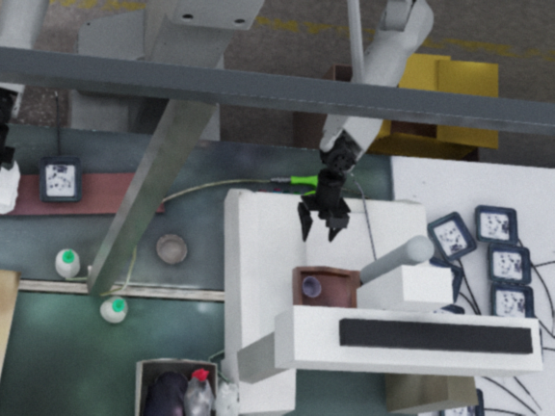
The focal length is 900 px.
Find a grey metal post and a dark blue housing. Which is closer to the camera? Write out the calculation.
Grey metal post: at (135, 215), depth ≈ 155.6 cm
Dark blue housing: at (444, 230), depth ≈ 246.0 cm
Comparison: 155.6 < 246.0
Closer: grey metal post
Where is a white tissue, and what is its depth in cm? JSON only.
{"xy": [5, 192], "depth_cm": 220.5}
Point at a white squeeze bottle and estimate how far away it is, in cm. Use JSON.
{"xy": [67, 272], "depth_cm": 219.6}
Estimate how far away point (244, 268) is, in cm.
218.7
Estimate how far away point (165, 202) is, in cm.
236.6
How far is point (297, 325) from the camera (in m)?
1.71
